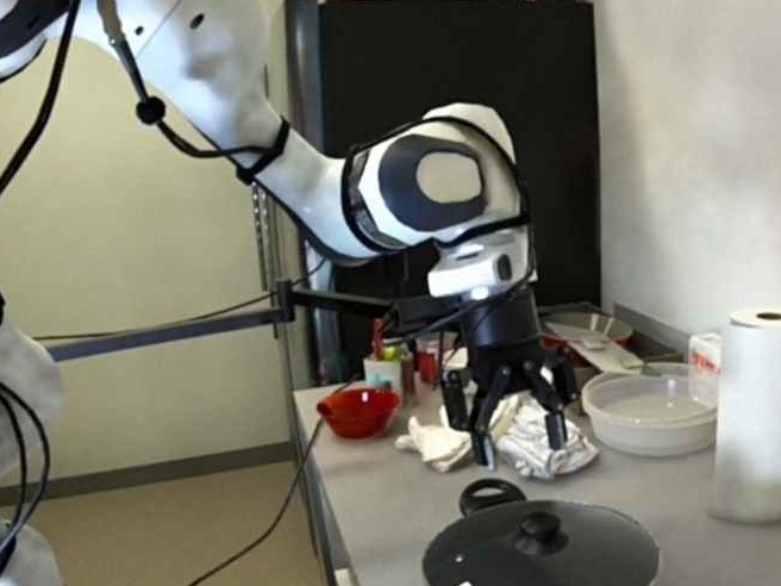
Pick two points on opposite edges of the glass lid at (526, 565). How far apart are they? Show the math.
Real size ≈ 24.3 cm
Opposite edges: (421, 565), (660, 565)
Apparent size = 660 − 421 = 239 px
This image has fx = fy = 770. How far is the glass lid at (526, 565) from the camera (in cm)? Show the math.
Distance from the camera = focal length × real size / apparent size = 770 × 24.3 / 239 = 78.3 cm
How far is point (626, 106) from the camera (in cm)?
168.9
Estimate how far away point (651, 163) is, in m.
1.635
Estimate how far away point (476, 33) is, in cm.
166.2
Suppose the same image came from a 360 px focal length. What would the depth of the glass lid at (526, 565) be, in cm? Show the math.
Distance from the camera = focal length × real size / apparent size = 360 × 24.3 / 239 = 36.6 cm
